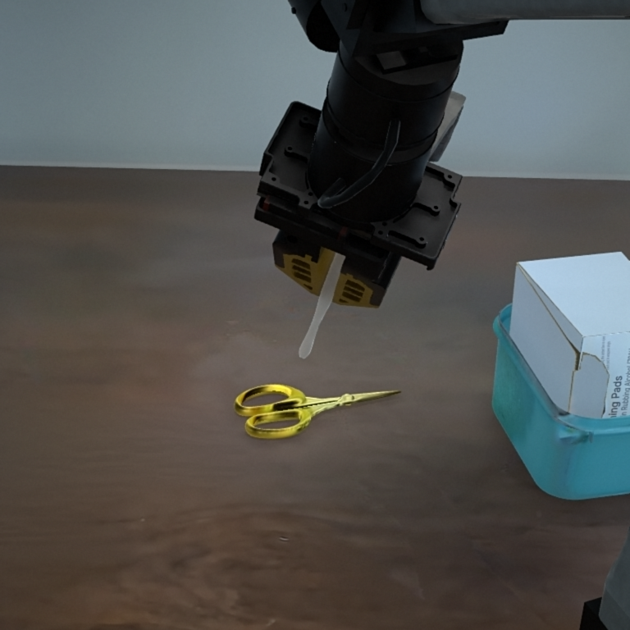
> Which one is deeper in the image, pixel (x=436, y=169) or pixel (x=524, y=263)?
pixel (x=524, y=263)
> Find the depth of the turquoise plastic container at (x=563, y=468).
about 1.070m
> The yellow handled scissors at (x=296, y=404) are less than 0.5m from camera, true? True or false?
false
> Camera-to-pixel (x=583, y=426) range?
about 1.044m
> Estimate the camera's range to pixel (x=352, y=207).
about 0.933m
> Between pixel (x=315, y=413) and pixel (x=376, y=161), which is further from where the shot was taken?
pixel (x=315, y=413)
> Estimate the distance from the camera to pixel (x=257, y=208).
about 0.951m
> Please compute the straight-line distance between the turquoise plastic container at (x=563, y=468) and the yellow handled scissors at (x=296, y=404).
about 0.177m
